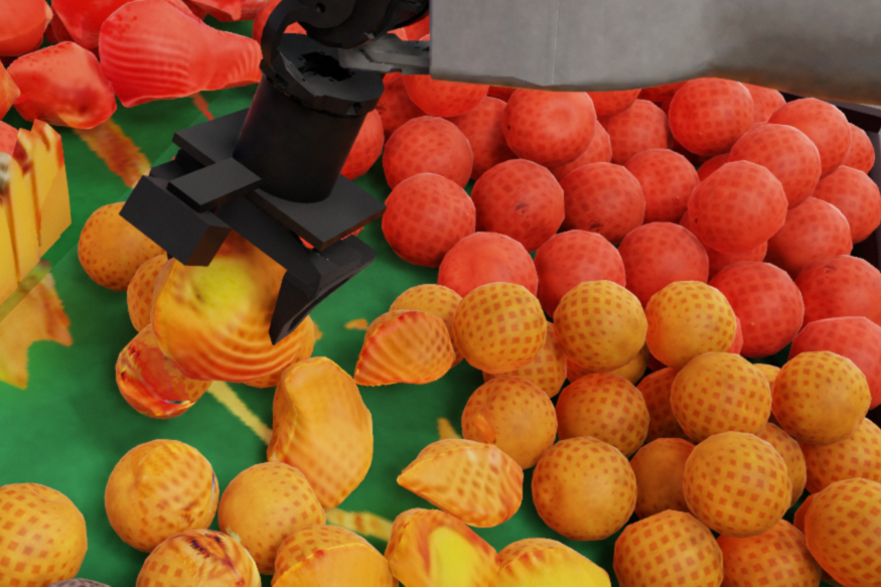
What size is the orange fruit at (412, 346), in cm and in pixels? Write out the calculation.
Physical size ≈ 6.4 cm
Opposite edges: (361, 349), (451, 344)
Size in pixels = sqrt((451 - 361)^2 + (349 - 344)^2) = 90 px
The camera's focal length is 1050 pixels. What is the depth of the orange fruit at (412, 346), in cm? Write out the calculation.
Depth = focal length * physical size / size in pixels = 1050 * 6.4 / 90 = 74.7 cm
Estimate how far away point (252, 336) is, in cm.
58.3
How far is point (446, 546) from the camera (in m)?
0.633
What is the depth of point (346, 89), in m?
0.519
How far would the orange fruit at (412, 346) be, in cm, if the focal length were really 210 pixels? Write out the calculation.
Depth = focal length * physical size / size in pixels = 210 * 6.4 / 90 = 14.9 cm
